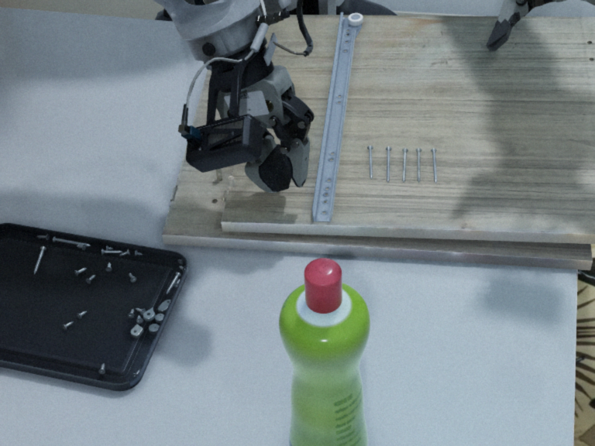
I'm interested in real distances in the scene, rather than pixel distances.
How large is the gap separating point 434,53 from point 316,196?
0.911ft

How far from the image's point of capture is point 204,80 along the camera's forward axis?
49.81 inches

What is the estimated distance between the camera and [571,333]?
100.1cm

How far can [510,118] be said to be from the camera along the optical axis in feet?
3.796

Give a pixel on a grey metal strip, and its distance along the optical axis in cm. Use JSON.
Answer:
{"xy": [339, 110], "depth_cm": 118.7}

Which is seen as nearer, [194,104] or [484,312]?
[484,312]

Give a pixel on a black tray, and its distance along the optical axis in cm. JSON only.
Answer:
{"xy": [56, 289], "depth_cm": 105.7}

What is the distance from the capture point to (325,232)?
107.5 cm

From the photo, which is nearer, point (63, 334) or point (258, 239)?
point (63, 334)

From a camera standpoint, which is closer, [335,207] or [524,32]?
[335,207]

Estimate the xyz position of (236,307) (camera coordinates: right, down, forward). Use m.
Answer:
(-0.060, 0.084, 1.041)

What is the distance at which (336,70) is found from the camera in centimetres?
123.7

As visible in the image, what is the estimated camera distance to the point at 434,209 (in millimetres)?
1070

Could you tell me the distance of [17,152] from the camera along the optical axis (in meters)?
1.214

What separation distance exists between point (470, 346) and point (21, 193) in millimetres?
521

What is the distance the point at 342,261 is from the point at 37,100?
0.453 m

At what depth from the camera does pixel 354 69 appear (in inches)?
48.71

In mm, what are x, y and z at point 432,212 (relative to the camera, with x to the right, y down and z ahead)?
(137, -11, 1068)

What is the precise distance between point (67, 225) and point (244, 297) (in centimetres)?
22.1
